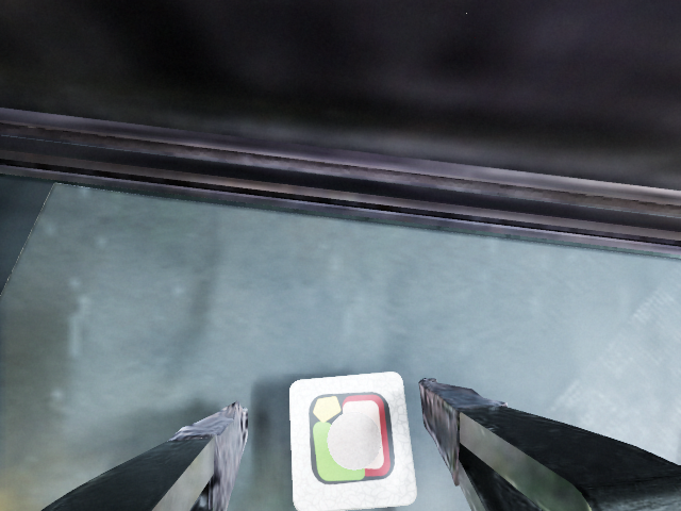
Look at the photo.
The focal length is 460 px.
### What's the camera depth reading for the spot at (276,503)?
0.153 m

### How far are the spot at (104,67) and the spot at (671,33) from each other?
0.176 m

### distance from the spot at (7,369) to the spot at (115,139)?
0.094 m

### Under 0.08 m from the camera, the spot at (477,405)? True or false?
false

### The spot at (477,405) and the spot at (356,361): distance?
0.059 m

### I'd like the distance from the camera to the spot at (104,67).
0.160 m

### Is the distance from the camera to the spot at (671,33) greater than the distance to the spot at (7,369)? True or false?
false

### What depth would a depth sensor at the camera report for the spot at (356,361)?
0.173 m

